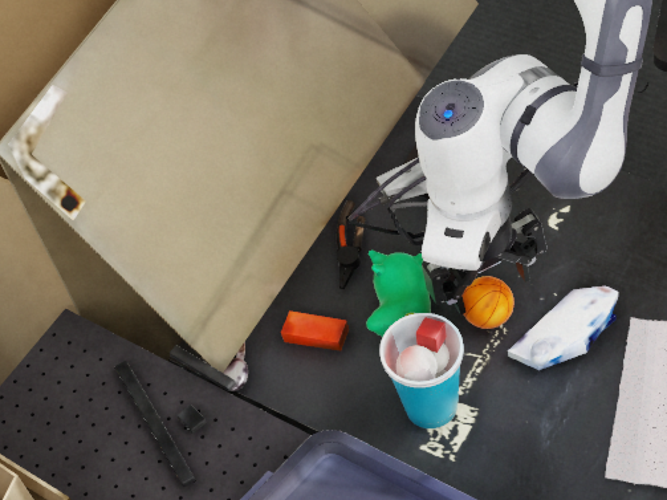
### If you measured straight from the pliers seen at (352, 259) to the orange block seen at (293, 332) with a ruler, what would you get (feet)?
0.4

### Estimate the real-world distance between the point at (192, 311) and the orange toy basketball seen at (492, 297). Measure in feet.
1.2

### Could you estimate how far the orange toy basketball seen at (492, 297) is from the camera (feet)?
6.7

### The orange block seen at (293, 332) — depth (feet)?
6.9

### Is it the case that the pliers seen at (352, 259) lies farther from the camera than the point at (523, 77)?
yes

